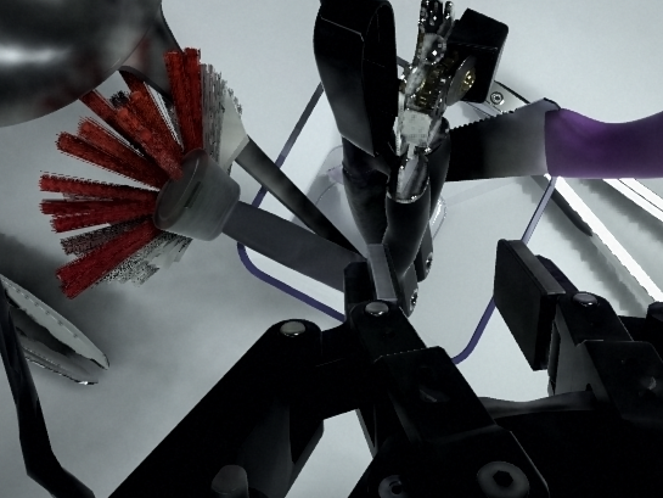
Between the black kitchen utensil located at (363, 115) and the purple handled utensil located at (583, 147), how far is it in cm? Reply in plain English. The direct distance between the purple handled utensil located at (583, 147) and the black kitchen utensil located at (363, 115) works out to 8 cm.
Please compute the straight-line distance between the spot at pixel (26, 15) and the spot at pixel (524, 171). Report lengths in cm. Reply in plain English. A straight line from the spot at pixel (26, 15) to the spot at pixel (524, 171) would be 19 cm long.
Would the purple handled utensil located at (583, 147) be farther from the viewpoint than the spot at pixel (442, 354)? Yes
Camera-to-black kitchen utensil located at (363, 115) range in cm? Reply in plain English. The estimated depth of the black kitchen utensil located at (363, 115) from the camera is 18 cm.
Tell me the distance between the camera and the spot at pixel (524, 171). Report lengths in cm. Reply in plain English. The estimated depth of the spot at pixel (524, 171) from the camera is 23 cm.
